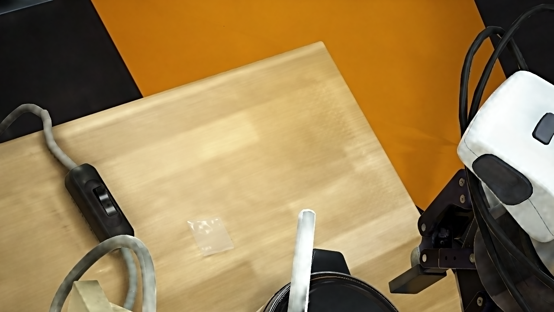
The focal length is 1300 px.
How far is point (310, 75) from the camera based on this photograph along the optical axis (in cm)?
104.5

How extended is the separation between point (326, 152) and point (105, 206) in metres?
0.210

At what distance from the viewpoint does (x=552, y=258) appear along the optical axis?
651 mm

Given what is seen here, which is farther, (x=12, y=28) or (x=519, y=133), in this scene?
(x=12, y=28)

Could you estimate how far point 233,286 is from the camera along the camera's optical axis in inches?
36.53

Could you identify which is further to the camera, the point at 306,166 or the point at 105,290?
the point at 306,166

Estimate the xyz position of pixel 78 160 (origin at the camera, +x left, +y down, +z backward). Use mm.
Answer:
(139, 3, -913)

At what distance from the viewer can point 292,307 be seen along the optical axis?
1.468 feet

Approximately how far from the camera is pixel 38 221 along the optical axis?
0.878 m

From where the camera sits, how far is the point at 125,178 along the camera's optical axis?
924mm

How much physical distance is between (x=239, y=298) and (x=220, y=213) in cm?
6.6

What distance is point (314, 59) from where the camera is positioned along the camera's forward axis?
41.50 inches

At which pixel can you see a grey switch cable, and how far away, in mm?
[47,134], 901 mm

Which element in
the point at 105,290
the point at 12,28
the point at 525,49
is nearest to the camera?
the point at 105,290

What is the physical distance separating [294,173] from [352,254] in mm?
75

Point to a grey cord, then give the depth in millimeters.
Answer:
(129,264), 884 millimeters

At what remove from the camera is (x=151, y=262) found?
577 mm

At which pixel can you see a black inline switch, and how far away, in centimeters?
[105,219], 88.0 centimeters

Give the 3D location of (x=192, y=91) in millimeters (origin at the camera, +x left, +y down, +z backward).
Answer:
(64, -49, -984)
